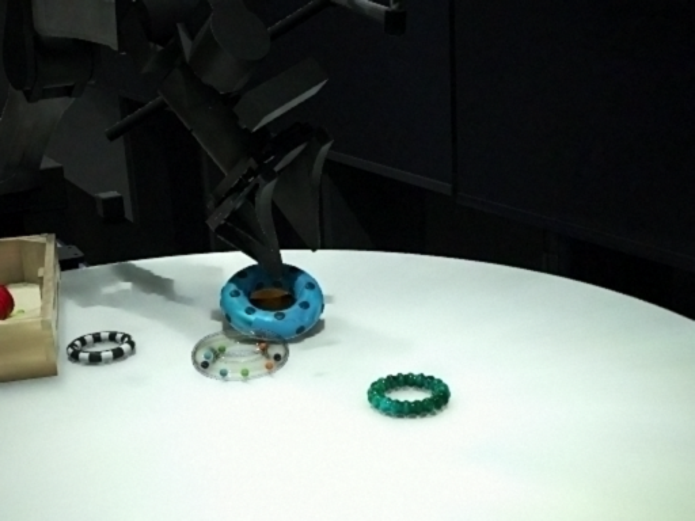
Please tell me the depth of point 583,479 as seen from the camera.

~640 mm.

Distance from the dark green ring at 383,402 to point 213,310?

~304 mm.

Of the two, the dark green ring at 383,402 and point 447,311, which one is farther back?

Point 447,311.

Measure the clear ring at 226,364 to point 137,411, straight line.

~82 mm.

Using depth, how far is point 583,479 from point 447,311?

~342 mm.

